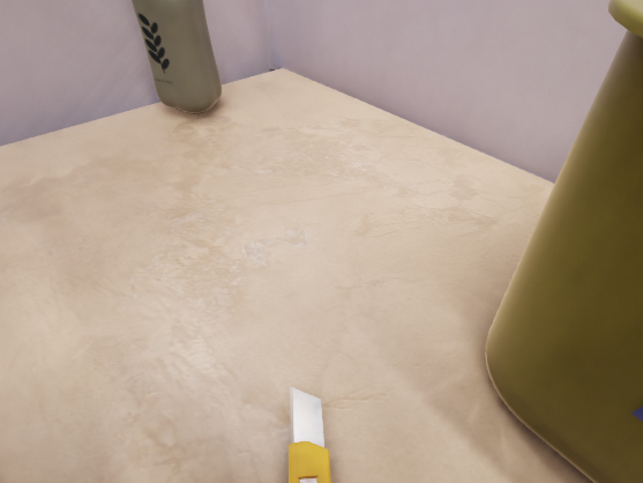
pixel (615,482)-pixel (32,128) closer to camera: pixel (615,482)
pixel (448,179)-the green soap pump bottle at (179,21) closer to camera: pixel (448,179)
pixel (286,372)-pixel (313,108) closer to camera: pixel (286,372)
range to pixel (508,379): 0.174m
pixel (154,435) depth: 0.174m
